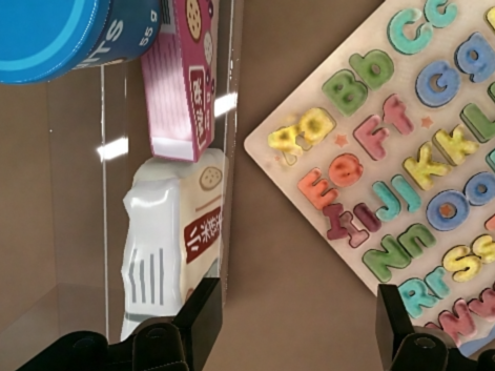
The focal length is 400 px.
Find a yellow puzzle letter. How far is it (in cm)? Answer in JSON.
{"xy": [287, 139], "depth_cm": 34.3}
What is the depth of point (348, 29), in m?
0.331
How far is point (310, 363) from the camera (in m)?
0.407
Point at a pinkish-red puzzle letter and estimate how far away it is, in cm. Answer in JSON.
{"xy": [491, 302], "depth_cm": 36.6}
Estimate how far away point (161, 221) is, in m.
0.271
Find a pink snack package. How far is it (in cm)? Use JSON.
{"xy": [184, 28], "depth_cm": 25.9}
